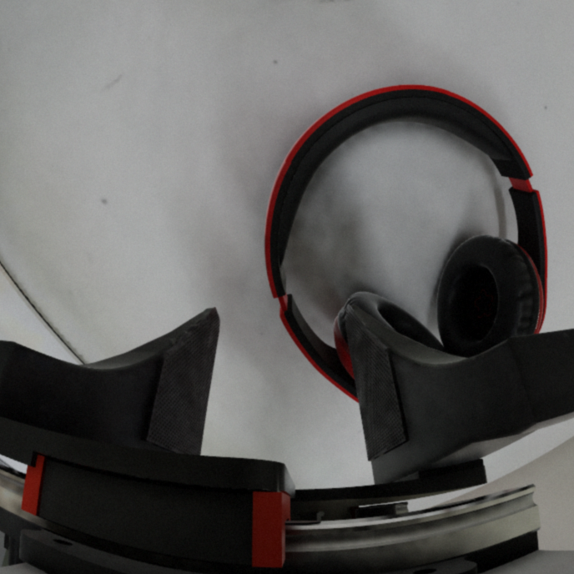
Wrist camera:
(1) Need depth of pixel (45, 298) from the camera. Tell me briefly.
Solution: The range from the camera to pixel (45, 298) is 8.6 inches.
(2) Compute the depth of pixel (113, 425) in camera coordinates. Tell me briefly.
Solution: The camera sees pixel (113, 425) at a depth of 2.4 inches.
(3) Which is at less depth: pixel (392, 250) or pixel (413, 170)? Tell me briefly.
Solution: Of the two, pixel (392, 250) and pixel (413, 170), the one nearest the camera is pixel (413, 170).
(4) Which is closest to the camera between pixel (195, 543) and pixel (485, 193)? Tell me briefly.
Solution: Checking pixel (195, 543) against pixel (485, 193), the one with less depth is pixel (195, 543).
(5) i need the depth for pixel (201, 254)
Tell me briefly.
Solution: Pixel (201, 254) lies at roughly 8.2 inches from the camera.
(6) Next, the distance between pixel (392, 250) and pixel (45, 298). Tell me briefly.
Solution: The 3D distance between pixel (392, 250) and pixel (45, 298) comes to 10.8 inches.
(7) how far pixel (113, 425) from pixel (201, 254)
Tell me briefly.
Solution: The real-world distance between pixel (113, 425) and pixel (201, 254) is approximately 6.2 inches.
